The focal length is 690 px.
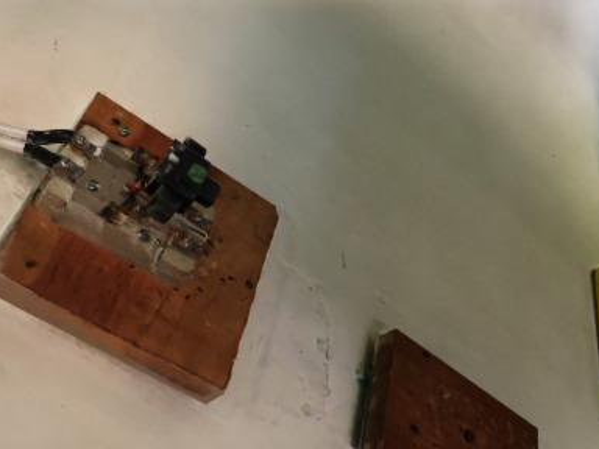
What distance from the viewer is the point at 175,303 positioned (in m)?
0.348

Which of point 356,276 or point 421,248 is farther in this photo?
point 421,248

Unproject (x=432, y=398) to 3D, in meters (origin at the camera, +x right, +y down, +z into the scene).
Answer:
(0.084, 0.109, 0.439)

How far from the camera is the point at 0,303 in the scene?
314 mm

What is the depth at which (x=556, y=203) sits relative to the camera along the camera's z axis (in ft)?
2.350

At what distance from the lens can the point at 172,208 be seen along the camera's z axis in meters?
0.308

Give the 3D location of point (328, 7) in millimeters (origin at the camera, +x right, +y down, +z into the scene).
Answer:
(26, -196, 625)

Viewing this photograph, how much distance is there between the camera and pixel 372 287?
0.478m

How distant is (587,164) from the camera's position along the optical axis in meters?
0.812

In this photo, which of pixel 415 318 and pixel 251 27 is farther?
pixel 251 27

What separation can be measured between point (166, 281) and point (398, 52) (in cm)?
40.4

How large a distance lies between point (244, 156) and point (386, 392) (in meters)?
0.175

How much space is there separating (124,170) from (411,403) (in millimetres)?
221

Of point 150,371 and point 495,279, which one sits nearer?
point 150,371

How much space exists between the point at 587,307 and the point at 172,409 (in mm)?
452

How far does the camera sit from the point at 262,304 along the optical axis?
0.409m

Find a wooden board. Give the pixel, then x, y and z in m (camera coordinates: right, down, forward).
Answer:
(187, 287), at (-0.058, 0.033, 0.358)

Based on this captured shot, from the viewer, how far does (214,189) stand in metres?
0.327
